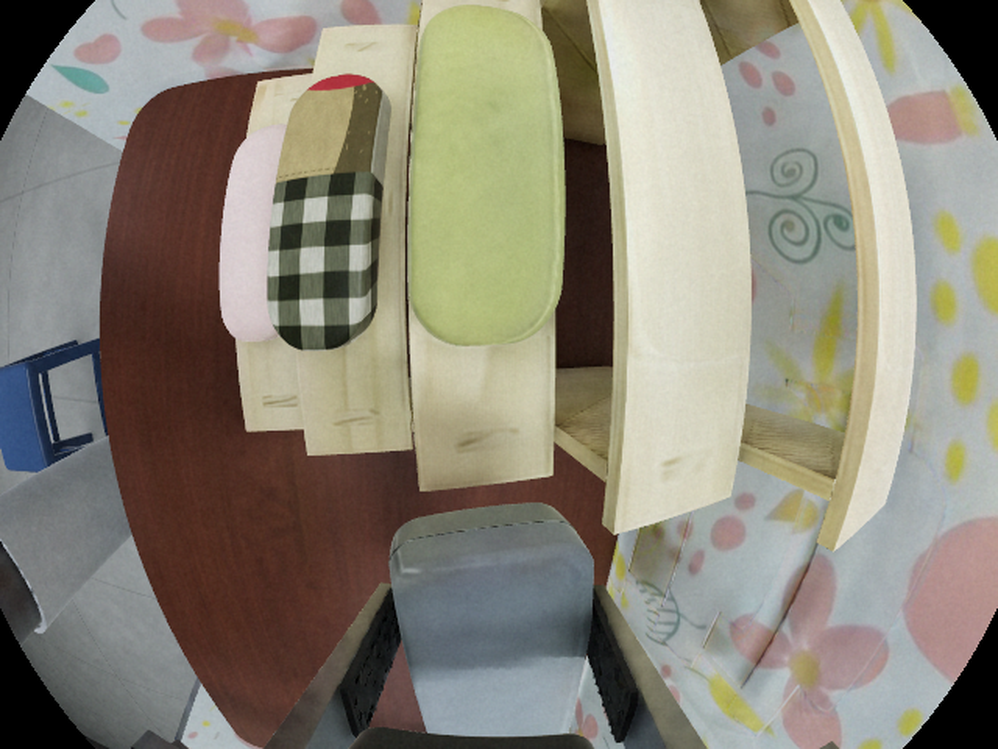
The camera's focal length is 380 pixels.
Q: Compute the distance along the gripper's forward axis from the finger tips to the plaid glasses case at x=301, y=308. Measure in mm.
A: 57
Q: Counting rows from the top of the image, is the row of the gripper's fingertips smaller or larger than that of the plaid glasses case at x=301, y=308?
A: Larger.
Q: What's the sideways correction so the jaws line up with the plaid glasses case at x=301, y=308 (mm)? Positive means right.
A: -95
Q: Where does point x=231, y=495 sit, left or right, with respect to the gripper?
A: left
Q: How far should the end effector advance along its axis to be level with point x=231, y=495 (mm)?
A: 190
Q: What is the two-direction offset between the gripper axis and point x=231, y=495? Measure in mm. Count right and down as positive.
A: -265, 36
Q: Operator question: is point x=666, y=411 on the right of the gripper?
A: Yep.
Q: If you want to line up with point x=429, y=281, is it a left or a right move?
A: left
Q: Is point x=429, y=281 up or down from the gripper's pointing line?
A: up
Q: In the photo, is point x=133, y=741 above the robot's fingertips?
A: Nope.
